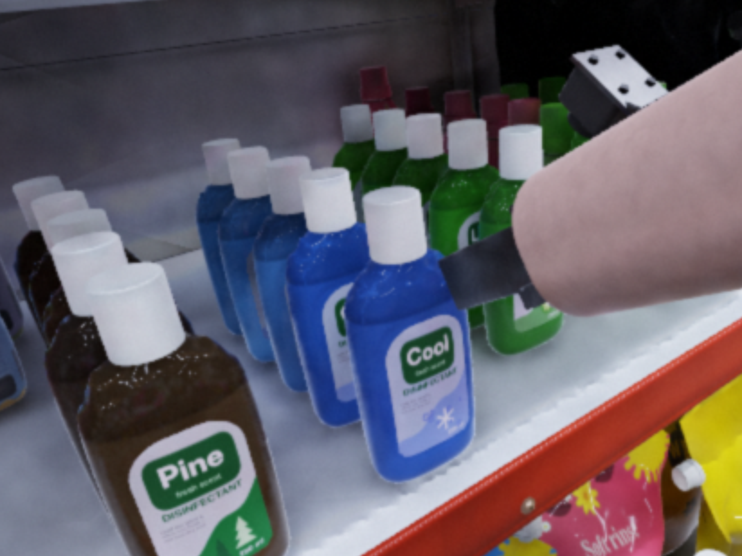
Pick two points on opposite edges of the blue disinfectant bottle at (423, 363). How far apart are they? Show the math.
True span ≈ 7.1 cm
Edges: (353, 376), (471, 355)
Apparent span = √((471 − 353)² + (376 − 355)²) = 120 px
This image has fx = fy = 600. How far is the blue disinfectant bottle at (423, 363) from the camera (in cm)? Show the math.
Distance from the camera = focal length × true span / apparent span = 600 × 7.1 / 120 = 35.5 cm
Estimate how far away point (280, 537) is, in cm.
30.9
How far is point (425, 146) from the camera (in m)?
0.52
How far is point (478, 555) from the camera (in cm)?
34.9
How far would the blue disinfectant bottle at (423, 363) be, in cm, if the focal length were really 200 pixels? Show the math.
Distance from the camera = focal length × true span / apparent span = 200 × 7.1 / 120 = 11.8 cm
